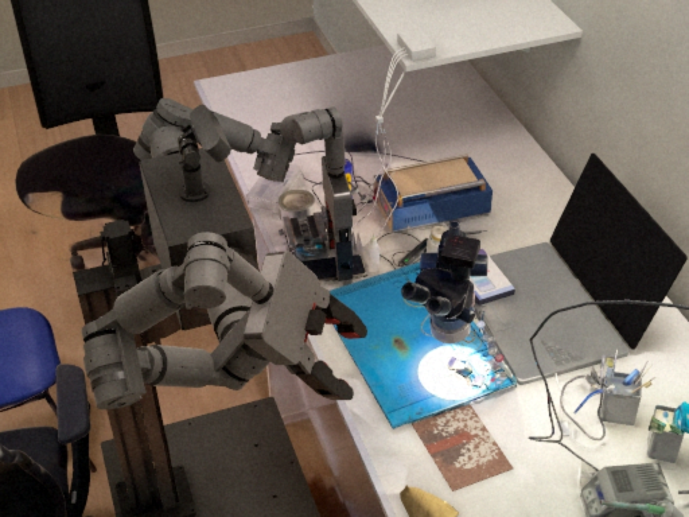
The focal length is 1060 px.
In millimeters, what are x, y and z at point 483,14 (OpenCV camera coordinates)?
(392, -688, 2992)

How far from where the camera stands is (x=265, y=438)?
3.031 m

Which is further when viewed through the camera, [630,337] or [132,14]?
[132,14]

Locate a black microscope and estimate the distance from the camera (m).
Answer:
(439, 299), 2.215 m

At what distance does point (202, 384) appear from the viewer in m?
1.977

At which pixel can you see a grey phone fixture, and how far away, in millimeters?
(296, 234), 2863 millimeters

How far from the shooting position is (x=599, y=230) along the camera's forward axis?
269.9 cm

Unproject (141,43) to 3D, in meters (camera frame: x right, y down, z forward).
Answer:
(-0.744, -0.789, 3.901)

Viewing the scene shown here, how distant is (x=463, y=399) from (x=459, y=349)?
159 mm

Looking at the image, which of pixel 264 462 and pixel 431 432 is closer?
pixel 431 432

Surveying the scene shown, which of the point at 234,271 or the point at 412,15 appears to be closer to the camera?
the point at 234,271

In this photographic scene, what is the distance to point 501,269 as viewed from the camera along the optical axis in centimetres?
280.7

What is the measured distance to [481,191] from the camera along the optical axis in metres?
2.945

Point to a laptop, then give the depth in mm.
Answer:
[618,265], 2629 mm

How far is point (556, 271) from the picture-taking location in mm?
2799

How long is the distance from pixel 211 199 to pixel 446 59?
88.3cm

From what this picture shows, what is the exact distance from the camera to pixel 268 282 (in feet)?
5.982

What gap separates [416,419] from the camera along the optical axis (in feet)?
7.982

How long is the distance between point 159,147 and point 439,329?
2.580ft

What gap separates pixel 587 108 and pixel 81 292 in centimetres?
151.0
